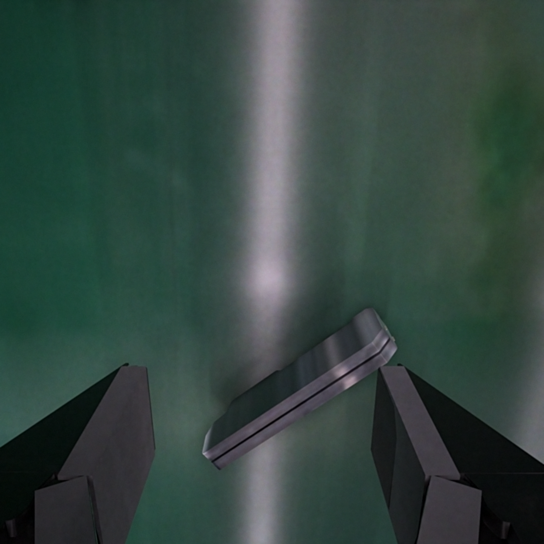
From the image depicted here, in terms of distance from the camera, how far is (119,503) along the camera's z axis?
0.308 feet

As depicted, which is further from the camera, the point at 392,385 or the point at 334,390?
the point at 334,390

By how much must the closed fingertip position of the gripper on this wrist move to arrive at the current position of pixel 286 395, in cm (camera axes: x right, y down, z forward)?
(0.7, 0.3, 1.8)

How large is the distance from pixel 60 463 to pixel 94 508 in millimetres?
10

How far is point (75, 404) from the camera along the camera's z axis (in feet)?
0.327

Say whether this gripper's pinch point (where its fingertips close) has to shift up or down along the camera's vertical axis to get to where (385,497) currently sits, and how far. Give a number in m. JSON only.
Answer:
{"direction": "down", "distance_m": 0.018}

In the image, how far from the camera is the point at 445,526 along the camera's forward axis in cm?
7.0

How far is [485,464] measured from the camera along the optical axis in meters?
0.083

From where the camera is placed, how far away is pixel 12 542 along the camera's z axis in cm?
7.8

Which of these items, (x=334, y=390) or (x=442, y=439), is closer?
(x=442, y=439)

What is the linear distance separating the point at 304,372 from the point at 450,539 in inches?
3.11

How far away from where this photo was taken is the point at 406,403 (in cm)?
9.9

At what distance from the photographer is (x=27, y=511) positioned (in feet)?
0.243

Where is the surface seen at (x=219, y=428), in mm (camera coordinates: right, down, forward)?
(-18, 52, 153)

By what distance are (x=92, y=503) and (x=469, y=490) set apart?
65 millimetres

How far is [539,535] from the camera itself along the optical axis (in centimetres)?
6.9

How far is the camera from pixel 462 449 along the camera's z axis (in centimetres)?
8.7

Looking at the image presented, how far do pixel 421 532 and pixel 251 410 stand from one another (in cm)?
8.4

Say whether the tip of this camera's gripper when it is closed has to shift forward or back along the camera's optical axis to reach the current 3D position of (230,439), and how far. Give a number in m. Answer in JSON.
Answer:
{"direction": "forward", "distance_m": 0.022}

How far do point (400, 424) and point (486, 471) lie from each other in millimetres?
19

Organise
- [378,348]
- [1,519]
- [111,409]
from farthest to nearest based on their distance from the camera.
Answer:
[378,348] → [111,409] → [1,519]

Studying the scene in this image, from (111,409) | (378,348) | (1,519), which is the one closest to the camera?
(1,519)

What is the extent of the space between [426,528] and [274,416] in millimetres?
75

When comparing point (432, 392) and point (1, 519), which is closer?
point (1, 519)

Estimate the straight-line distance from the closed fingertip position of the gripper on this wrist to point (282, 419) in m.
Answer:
0.023

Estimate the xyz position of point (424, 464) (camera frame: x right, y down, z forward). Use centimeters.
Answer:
(2.7, 3.4, 8.2)

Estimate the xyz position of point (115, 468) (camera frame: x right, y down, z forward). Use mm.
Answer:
(-31, 39, 92)
